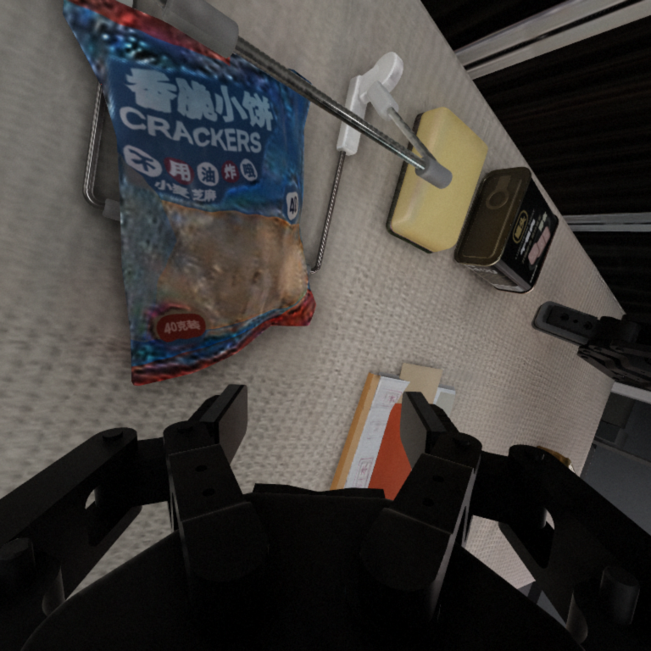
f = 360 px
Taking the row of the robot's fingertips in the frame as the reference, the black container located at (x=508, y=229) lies above it.
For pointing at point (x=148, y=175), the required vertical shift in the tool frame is up.
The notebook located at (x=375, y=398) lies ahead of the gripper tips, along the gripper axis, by 167 millimetres.
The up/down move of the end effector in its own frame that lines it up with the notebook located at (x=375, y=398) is 66 millimetres down.
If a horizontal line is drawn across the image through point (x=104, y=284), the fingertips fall below it.
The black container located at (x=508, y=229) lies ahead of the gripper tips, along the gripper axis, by 191 millimetres.
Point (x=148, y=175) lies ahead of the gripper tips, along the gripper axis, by 31 millimetres.
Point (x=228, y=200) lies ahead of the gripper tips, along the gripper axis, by 41 millimetres.
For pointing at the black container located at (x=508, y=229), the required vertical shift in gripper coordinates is up.
